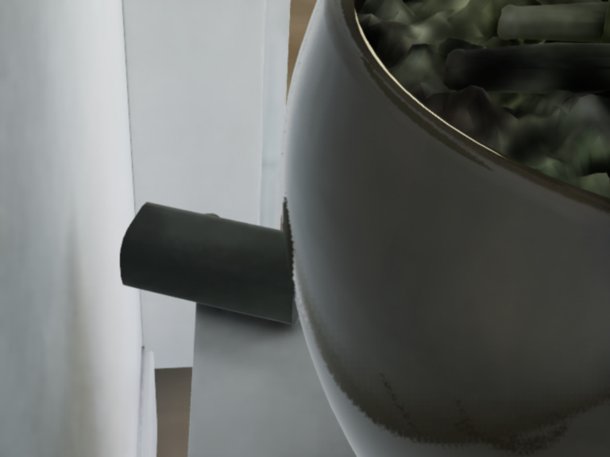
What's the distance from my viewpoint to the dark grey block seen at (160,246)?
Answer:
53 cm
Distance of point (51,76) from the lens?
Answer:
48 cm
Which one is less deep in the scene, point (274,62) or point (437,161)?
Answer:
point (437,161)
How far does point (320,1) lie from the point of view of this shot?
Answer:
33 cm
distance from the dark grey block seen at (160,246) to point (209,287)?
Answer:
3 cm
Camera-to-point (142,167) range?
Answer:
103 cm
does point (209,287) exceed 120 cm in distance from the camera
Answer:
no
